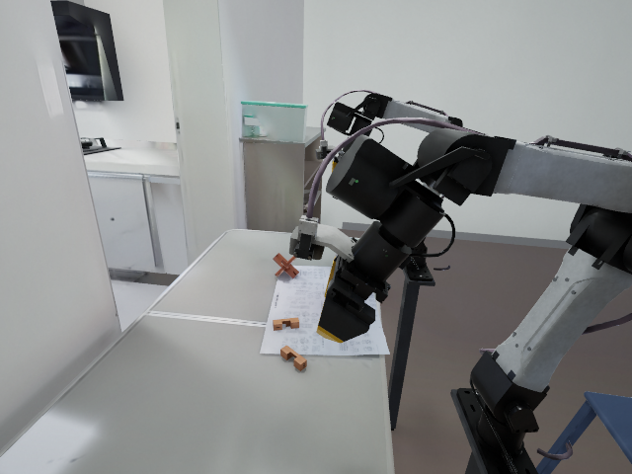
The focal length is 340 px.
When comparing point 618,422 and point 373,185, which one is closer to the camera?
point 373,185

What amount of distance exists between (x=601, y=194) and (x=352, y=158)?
0.279 m

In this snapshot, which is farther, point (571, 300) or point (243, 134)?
point (243, 134)

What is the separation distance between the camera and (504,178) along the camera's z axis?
350 mm

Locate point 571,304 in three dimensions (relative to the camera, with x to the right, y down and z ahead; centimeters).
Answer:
(32.2, 8.5, 43.3)

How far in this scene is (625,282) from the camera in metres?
0.414

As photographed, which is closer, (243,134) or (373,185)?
(373,185)

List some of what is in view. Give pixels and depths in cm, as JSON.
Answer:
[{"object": "wooden burr puzzle", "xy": [277, 258], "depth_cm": 105.3}, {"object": "translucent green box", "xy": [263, 117], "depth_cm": 161.6}]

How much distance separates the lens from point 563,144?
37.2cm

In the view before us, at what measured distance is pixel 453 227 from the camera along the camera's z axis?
40.9 cm

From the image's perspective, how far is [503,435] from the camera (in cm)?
51.2

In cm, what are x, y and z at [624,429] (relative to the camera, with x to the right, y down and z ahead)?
(82.1, 51.1, 91.5)

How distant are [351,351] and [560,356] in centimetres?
39.8

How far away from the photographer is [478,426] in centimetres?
55.9

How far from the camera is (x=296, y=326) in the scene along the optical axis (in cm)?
82.5

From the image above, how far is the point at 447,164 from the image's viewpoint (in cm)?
32.3

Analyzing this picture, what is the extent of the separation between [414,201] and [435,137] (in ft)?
0.245

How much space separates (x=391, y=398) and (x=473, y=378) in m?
0.891
